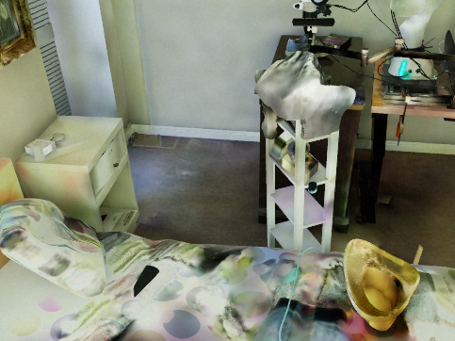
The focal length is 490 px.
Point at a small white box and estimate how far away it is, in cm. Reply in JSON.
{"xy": [47, 149], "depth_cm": 223.1}
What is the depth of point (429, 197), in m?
2.921
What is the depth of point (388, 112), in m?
2.232
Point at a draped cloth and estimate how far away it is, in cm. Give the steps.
Pixel: (311, 98)
Endpoints: (261, 103), (346, 85)
Apparent span = sqrt((346 - 261)^2 + (103 - 85)^2) = 87 px
True span: about 33.5 cm
Distance = focal length * true span / apparent span = 490 * 33.5 / 87 = 188.7 cm
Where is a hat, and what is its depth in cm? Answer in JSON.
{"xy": [387, 284], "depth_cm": 178.4}
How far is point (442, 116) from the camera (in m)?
2.168
